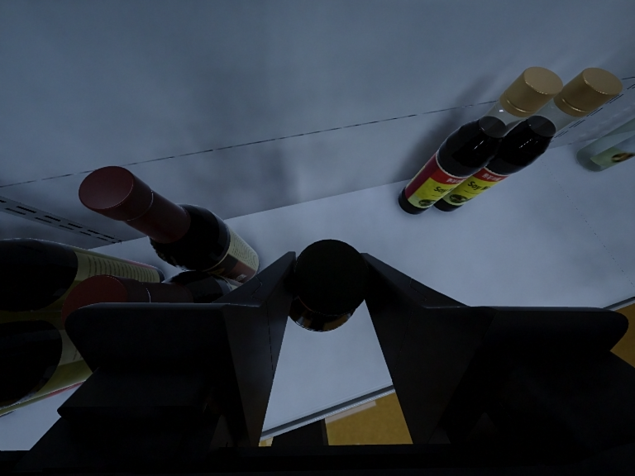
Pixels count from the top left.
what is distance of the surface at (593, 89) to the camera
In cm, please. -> about 18.3 centimetres
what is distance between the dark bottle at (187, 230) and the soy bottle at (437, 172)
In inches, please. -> about 12.7 inches
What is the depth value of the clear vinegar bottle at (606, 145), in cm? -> about 41.6 centimetres
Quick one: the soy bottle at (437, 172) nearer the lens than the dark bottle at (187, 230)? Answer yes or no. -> no
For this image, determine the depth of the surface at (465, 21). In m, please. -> about 0.171 metres
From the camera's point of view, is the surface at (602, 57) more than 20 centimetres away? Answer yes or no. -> yes
